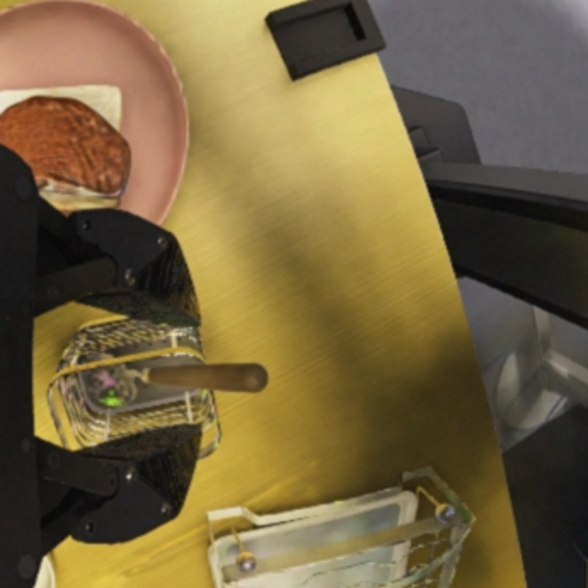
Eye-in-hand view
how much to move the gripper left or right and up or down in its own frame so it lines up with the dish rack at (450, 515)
Right 142 millimeters, then down 141 millimeters
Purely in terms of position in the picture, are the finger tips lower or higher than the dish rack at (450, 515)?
Higher
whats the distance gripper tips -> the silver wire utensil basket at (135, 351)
Roughly 158 millimeters
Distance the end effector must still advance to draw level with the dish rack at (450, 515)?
Roughly 256 millimeters
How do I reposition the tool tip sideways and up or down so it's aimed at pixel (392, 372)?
Right 83 millimeters, then up 1 millimeter
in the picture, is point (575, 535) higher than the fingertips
No
